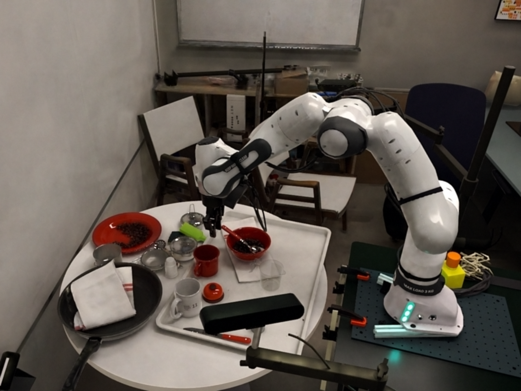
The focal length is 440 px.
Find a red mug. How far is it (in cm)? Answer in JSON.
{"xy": [206, 269], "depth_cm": 150.7}
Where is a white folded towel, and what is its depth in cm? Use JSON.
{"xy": [97, 308], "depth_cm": 133.2}
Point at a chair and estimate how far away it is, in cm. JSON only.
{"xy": [184, 115], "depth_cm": 289.1}
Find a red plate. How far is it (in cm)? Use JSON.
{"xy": [105, 233], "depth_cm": 171.3}
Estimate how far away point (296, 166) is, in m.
3.162
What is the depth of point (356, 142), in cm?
103.3
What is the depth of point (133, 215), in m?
1.801
